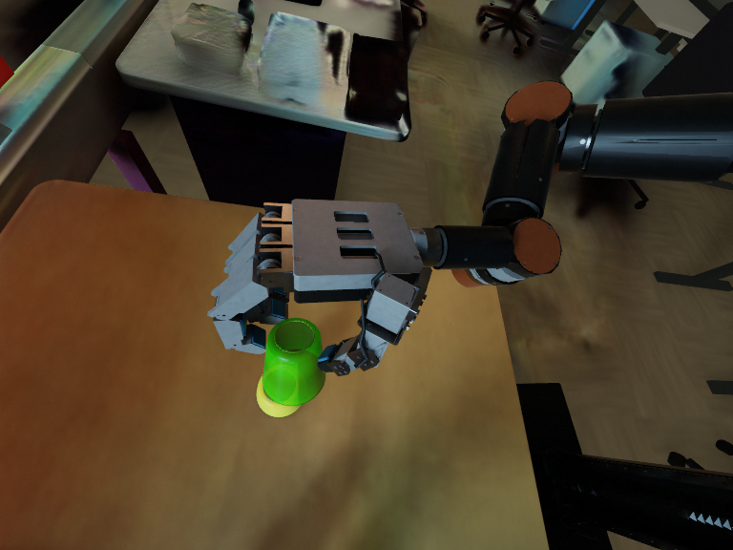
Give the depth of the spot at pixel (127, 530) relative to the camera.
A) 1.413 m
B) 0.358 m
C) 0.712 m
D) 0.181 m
B)
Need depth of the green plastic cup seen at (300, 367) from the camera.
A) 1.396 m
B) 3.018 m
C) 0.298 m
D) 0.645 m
C)
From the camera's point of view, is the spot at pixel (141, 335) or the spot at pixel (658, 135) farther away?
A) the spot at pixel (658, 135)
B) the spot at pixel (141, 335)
B)
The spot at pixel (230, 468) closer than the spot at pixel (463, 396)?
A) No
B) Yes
B)
